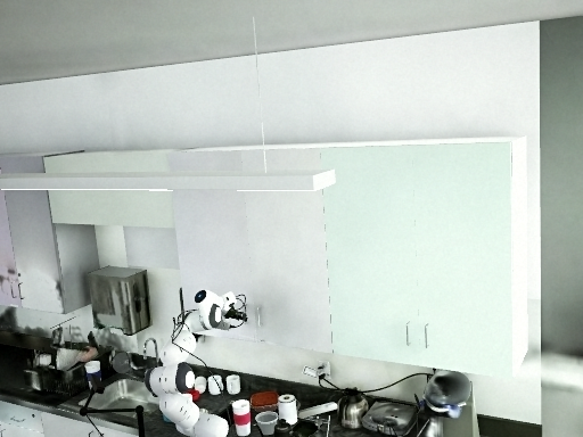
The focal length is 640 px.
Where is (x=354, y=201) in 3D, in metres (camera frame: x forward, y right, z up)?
(2.864, 0.281, 0.073)

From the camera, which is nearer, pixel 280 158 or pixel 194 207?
pixel 280 158

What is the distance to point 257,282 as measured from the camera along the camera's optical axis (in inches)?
126.30

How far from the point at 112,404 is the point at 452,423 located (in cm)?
214.8

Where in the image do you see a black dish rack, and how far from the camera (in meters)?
(60, 379), 3.900 meters

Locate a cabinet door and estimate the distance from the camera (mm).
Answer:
(301,318), 3121 mm

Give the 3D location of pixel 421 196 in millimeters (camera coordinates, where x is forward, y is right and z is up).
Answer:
(2706, 547, 93)

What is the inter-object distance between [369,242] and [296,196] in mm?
410

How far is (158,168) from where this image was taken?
3.388 metres

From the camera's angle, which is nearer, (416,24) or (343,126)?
(416,24)

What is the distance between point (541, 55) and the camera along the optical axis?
2679 millimetres

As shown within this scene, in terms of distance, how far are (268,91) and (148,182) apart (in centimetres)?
139.9

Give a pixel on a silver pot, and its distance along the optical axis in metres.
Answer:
(347, 405), 3.250 metres

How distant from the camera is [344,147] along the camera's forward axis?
111.97 inches

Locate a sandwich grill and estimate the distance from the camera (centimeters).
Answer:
(403, 414), 317.7 centimeters

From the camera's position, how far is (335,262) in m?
2.970

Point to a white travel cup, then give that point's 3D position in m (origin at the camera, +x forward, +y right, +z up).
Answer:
(241, 429), at (3.258, -0.250, -1.067)

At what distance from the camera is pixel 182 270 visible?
11.269 feet

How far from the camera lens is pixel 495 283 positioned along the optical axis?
8.604ft

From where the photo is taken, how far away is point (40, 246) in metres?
3.978

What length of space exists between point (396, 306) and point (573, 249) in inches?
31.10

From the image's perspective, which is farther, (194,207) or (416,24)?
(194,207)
